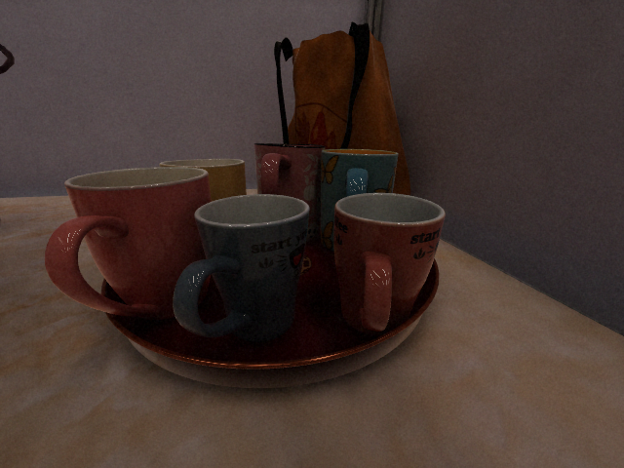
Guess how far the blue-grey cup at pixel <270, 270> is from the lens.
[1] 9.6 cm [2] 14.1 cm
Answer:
[2]
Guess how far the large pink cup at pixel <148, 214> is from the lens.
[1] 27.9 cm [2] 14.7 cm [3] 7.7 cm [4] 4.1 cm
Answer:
[2]
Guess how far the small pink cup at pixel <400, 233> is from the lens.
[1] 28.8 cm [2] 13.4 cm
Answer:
[2]
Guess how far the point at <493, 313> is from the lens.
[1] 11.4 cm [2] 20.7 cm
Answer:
[2]
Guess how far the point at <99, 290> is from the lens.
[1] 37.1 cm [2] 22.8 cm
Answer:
[2]
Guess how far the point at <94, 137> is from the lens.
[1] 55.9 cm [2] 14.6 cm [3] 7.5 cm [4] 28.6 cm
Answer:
[1]
